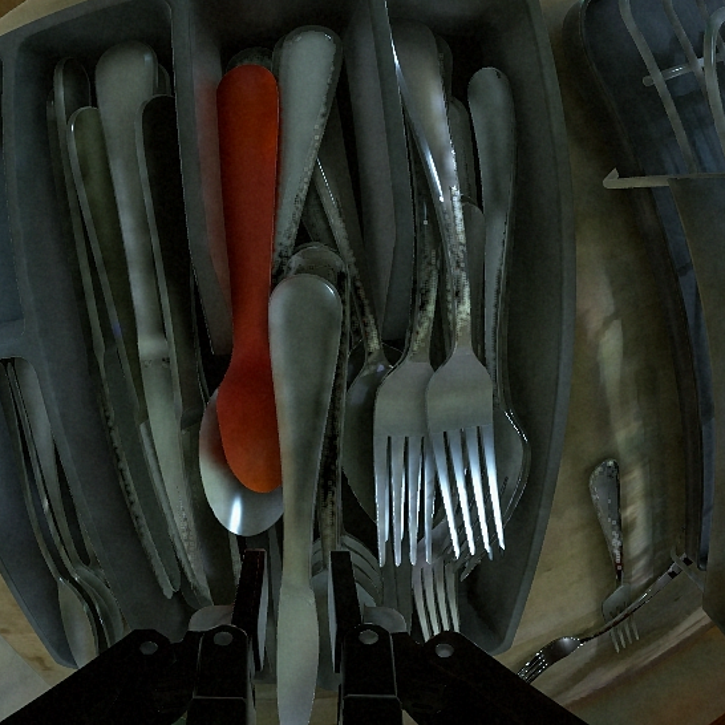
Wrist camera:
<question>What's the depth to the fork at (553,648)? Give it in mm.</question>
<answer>~246 mm</answer>
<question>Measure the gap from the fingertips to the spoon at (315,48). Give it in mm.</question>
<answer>~184 mm</answer>
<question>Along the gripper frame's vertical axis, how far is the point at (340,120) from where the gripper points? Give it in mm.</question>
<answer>158 mm up</answer>
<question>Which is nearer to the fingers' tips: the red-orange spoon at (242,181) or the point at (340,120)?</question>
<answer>The red-orange spoon at (242,181)</answer>
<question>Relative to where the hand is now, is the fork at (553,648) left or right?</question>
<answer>Right</answer>
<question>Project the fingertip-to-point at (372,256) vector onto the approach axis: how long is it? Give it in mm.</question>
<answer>~40 mm</answer>
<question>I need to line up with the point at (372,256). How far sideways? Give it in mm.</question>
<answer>27 mm right</answer>
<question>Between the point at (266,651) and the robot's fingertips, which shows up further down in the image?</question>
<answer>The point at (266,651)</answer>
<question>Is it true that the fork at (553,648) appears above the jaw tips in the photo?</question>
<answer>No</answer>
